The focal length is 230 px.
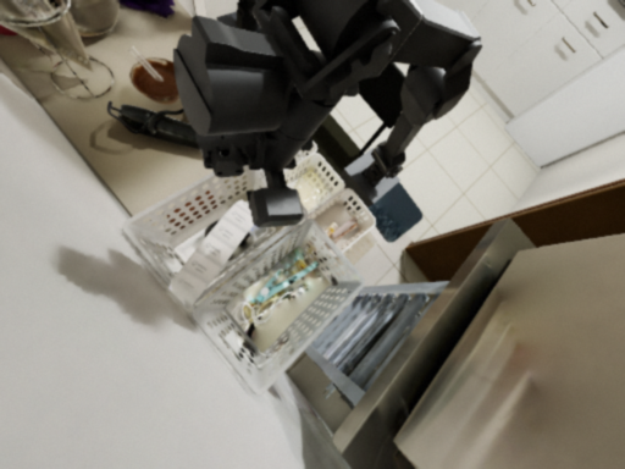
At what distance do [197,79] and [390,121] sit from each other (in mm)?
892

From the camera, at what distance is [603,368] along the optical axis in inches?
10.36

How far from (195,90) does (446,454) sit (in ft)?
1.587

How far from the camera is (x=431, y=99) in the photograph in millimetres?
325

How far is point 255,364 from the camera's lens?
45.1 cm

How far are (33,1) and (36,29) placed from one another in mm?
45

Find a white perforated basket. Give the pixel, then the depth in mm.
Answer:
(258, 371), 436 mm

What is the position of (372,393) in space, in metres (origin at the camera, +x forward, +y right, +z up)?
(0.411, 0.110, -0.290)

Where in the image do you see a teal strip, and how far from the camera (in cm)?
[264, 291], 48.9 cm

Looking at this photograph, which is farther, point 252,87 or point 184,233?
point 184,233

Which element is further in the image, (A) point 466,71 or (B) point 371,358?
(B) point 371,358

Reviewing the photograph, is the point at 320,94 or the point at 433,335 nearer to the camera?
the point at 320,94

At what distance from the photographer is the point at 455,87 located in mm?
293

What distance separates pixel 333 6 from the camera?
0.137 m

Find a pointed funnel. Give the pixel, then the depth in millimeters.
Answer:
[71,37], 455 millimeters

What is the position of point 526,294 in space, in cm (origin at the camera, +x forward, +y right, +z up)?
(41.9, 39.8, -11.2)

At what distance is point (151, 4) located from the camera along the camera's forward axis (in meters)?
0.635

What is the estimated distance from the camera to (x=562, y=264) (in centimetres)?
42.2

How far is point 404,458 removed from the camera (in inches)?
14.96

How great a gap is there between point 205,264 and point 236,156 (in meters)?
0.236
